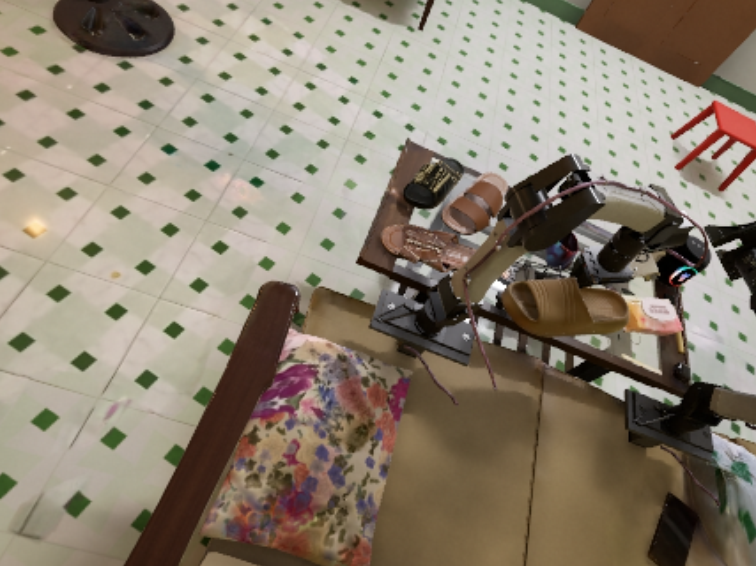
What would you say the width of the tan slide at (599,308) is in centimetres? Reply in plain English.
About 12.0 centimetres.
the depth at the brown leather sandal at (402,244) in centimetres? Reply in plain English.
The brown leather sandal at (402,244) sits about 109.0 centimetres away.
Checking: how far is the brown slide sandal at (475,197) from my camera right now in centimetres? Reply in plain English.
It's about 124.6 centimetres away.
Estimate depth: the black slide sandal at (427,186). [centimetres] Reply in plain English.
It's 114.4 centimetres away.
